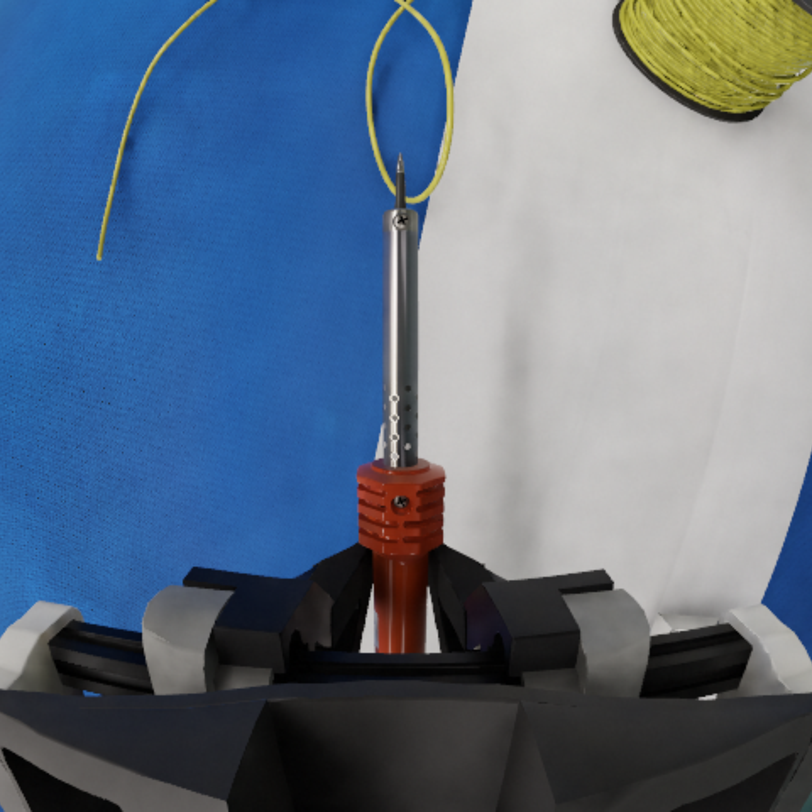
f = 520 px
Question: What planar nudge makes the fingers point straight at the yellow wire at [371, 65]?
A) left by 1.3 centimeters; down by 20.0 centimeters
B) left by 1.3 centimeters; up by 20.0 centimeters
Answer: B) left by 1.3 centimeters; up by 20.0 centimeters

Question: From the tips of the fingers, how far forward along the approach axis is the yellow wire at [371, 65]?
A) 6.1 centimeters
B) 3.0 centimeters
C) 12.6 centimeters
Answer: A) 6.1 centimeters

